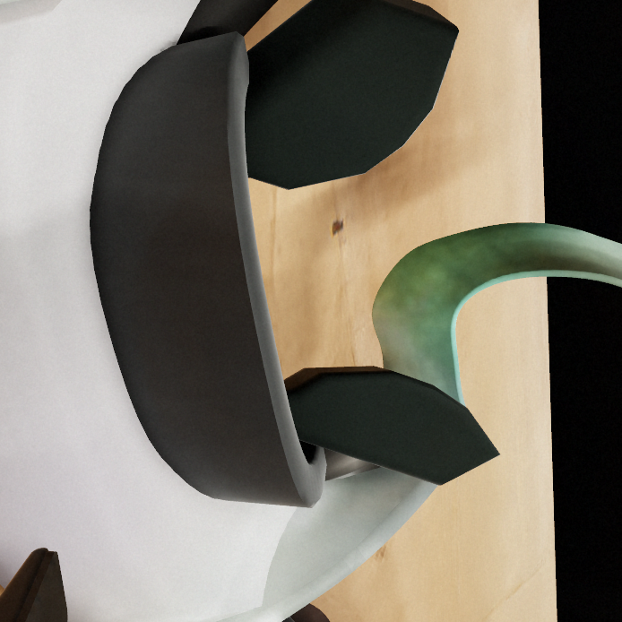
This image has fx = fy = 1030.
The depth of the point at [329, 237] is 0.35 m.
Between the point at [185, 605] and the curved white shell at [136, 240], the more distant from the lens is the point at [185, 605].
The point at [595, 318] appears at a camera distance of 0.82 m.
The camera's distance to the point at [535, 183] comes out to 0.46 m.
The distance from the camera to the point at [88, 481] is 0.24 m.
